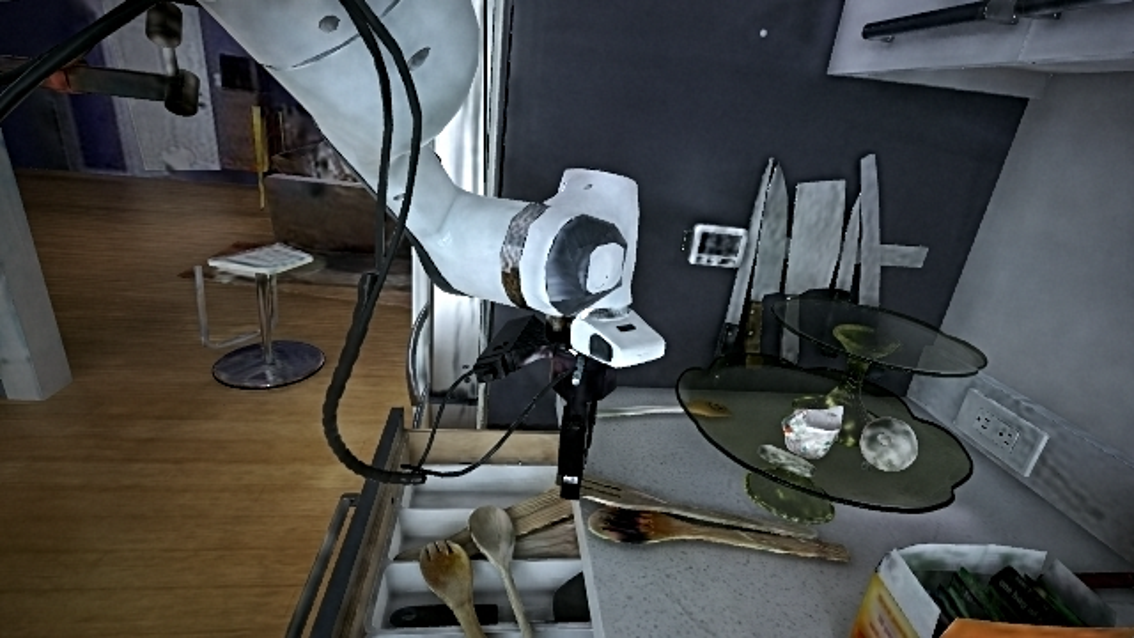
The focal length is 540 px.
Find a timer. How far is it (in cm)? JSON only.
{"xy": [714, 245], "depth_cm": 78.5}
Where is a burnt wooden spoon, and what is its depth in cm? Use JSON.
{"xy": [612, 521], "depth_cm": 59.3}
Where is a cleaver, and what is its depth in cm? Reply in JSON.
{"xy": [828, 206], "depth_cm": 79.5}
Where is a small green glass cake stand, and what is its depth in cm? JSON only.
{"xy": [886, 341], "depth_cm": 57.1}
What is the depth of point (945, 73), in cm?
73.5
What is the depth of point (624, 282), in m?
0.539
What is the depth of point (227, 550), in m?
1.594
